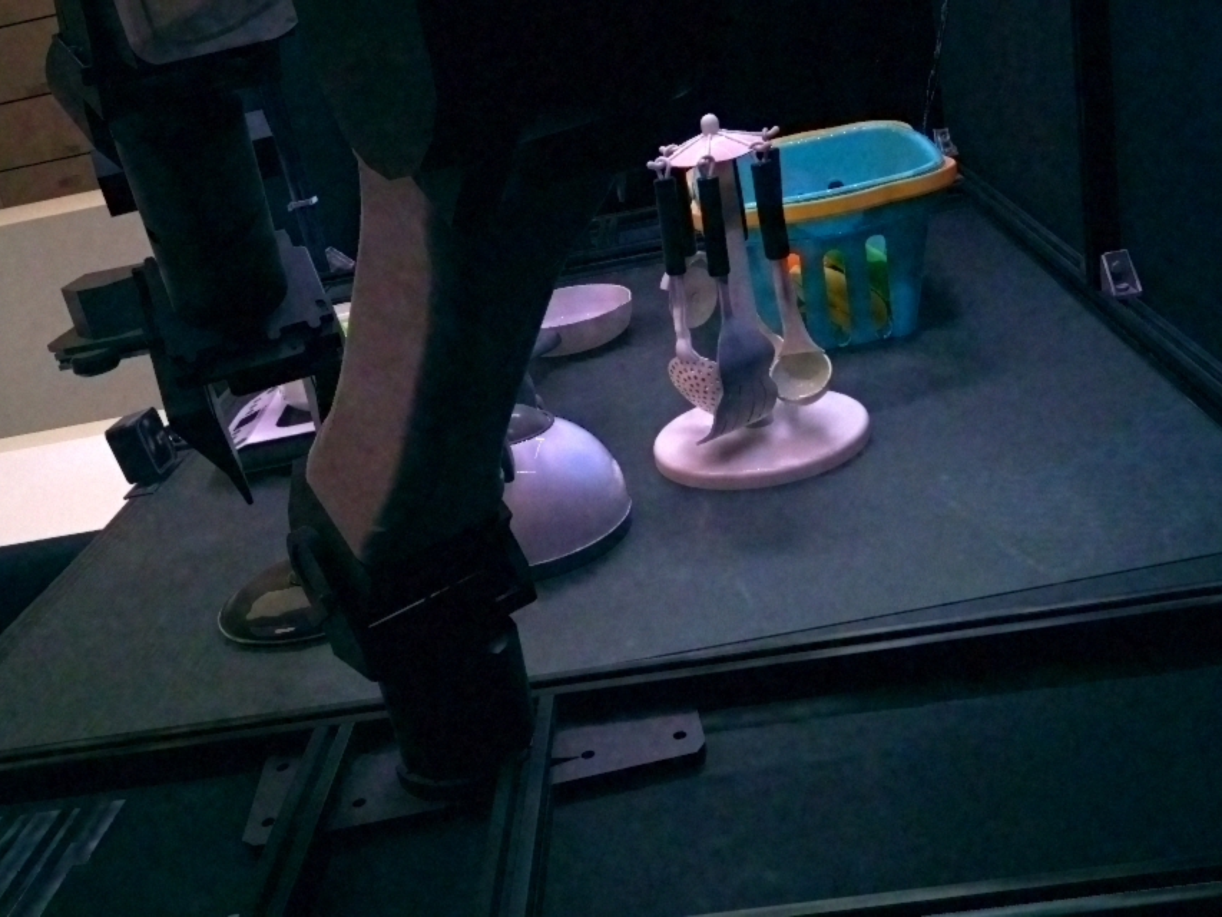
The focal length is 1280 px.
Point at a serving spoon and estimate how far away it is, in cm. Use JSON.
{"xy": [795, 380], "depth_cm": 80.9}
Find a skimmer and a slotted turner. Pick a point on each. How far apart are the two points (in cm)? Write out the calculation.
Skimmer: at (672, 218), depth ≈ 76.3 cm
Slotted turner: at (747, 399), depth ≈ 77.3 cm
Difference across the image ≈ 11.7 cm
Depth difference = 77.3 - 76.3 = 1.0 cm
Distance = √(difference across the image² + depth difference²) = √(11.7² + 1.0²) = 11.7 cm
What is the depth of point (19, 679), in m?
0.736
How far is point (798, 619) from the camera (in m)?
0.623
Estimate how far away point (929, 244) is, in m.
1.198
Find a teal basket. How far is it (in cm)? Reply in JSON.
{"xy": [890, 221], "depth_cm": 89.5}
